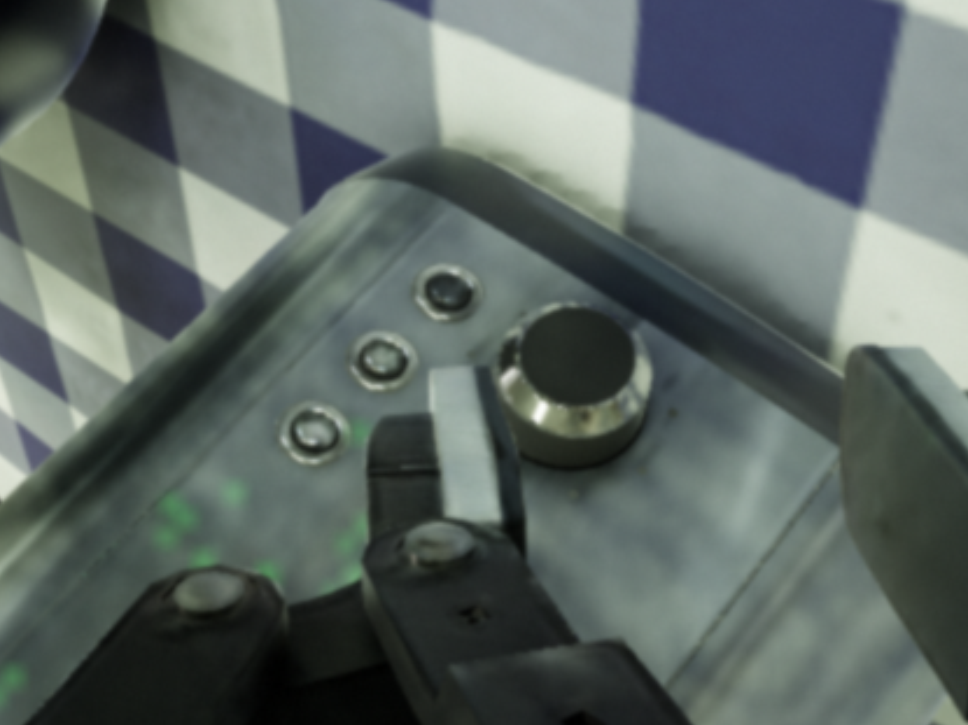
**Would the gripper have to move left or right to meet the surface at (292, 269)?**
Left.

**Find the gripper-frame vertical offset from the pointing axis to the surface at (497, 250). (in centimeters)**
Down by 1.6cm.

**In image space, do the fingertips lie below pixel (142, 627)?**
No.

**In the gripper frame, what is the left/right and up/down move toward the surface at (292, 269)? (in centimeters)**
Left by 4.4cm, down by 2.2cm.

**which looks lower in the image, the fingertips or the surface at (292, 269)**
The fingertips.

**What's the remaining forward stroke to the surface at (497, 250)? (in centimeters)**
Approximately 10.8cm.

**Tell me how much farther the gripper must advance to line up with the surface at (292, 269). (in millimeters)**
Approximately 112mm.

